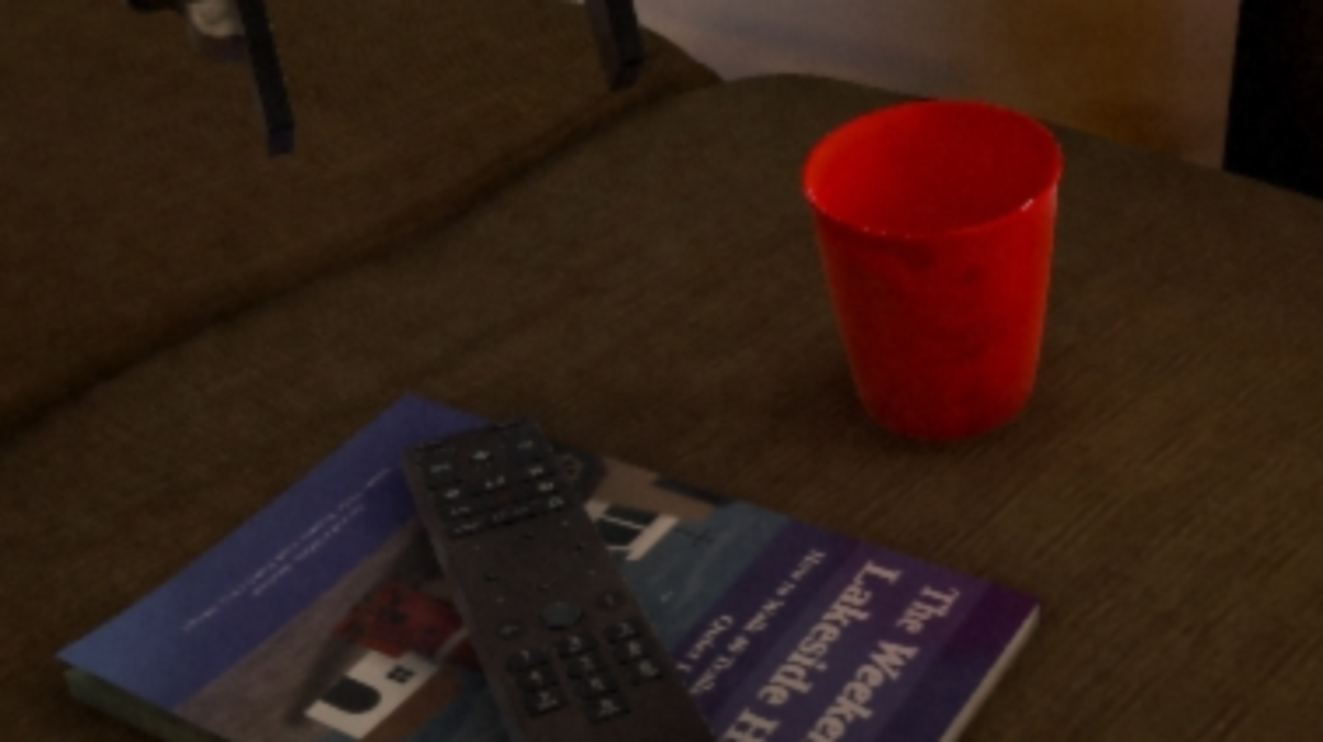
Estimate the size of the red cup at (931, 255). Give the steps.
Real size ≈ 10.5 cm
Edges: (931, 101), (931, 441)
Size in pixels = 441 - 101 = 340 px
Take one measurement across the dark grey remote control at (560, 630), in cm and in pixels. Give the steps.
Real size ≈ 4.4 cm
Edges: (480, 663), (636, 600)
Size in pixels = √((636 - 480)² + (663 - 600)²) = 168 px
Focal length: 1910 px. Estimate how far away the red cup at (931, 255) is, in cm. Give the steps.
Depth = focal length × real size / size in pixels = 1910 × 10.5 / 340 = 59.0 cm
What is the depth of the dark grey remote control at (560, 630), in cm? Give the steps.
Depth = focal length × real size / size in pixels = 1910 × 4.4 / 168 = 50.0 cm
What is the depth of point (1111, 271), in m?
0.653
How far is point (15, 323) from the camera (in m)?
0.695
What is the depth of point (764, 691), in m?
0.502
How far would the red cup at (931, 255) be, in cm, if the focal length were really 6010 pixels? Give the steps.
Depth = focal length × real size / size in pixels = 6010 × 10.5 / 340 = 185.6 cm
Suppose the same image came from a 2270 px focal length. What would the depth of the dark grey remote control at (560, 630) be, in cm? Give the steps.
Depth = focal length × real size / size in pixels = 2270 × 4.4 / 168 = 59.5 cm
